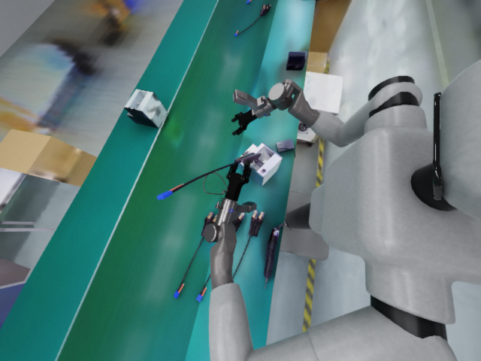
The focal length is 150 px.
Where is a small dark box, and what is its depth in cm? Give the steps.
Location: (294, 64)
Edges: (287, 61), (305, 61)
Size in pixels = 305 - 287 = 18 px
Physical size ~ 11.4 cm
Depth = focal length * physical size / size in pixels = 150 * 11.4 / 18 = 95.0 cm
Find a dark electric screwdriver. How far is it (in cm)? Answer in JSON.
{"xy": [269, 265], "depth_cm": 62.5}
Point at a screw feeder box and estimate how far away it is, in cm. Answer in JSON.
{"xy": [138, 110], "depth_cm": 78.2}
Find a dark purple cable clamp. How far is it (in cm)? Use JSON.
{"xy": [253, 156], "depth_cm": 54.9}
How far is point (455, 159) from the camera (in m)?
0.127
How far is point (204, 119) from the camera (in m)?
0.928
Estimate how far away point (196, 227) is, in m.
0.732
